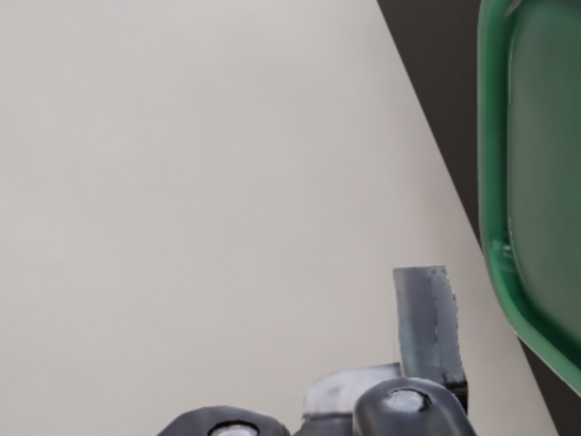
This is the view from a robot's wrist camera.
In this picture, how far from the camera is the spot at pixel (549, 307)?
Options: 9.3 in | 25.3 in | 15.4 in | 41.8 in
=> 9.3 in
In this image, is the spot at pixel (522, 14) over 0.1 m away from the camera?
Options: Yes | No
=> Yes
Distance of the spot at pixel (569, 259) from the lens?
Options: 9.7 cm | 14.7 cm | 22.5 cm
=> 22.5 cm
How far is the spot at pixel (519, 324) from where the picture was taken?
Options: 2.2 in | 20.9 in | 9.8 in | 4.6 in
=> 9.8 in
